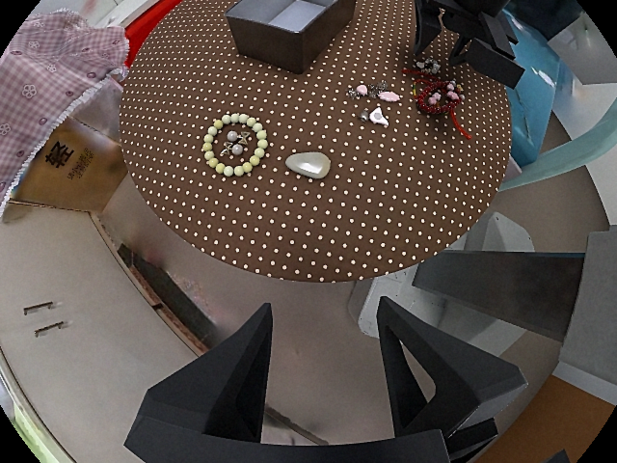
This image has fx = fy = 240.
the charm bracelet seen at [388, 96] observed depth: 23cm.
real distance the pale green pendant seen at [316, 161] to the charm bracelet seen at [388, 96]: 12cm.
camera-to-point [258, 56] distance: 23cm.
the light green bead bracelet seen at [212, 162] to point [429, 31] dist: 25cm.
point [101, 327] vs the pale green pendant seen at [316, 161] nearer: The pale green pendant seen at [316, 161].
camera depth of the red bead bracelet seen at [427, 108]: 23cm.
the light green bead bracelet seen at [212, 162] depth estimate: 22cm.
